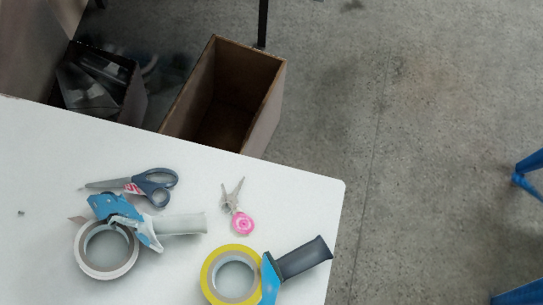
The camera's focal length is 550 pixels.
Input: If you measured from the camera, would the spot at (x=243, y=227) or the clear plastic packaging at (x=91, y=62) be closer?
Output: the spot at (x=243, y=227)
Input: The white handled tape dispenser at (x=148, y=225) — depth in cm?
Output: It's roughly 98.6cm from the lens.
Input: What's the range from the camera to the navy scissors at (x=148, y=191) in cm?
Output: It's 105.1cm away.
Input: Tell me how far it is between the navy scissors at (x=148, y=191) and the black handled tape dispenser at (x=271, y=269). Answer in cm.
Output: Roughly 27.9cm in a straight line.
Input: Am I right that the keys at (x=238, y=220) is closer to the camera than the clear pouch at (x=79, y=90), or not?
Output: yes
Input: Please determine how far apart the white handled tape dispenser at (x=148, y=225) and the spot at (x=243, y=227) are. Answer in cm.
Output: Estimated: 18.0cm.
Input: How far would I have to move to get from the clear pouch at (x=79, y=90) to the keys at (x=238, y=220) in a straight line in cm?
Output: Close to 80.7cm.
